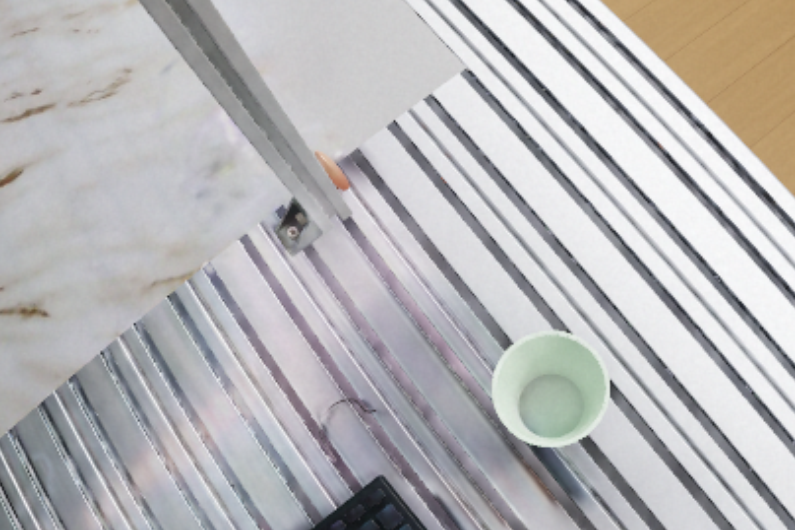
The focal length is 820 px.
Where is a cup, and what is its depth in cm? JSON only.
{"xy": [546, 367], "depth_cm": 61.1}
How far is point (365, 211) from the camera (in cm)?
68.2
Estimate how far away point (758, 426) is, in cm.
60.2
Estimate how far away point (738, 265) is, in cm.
64.3
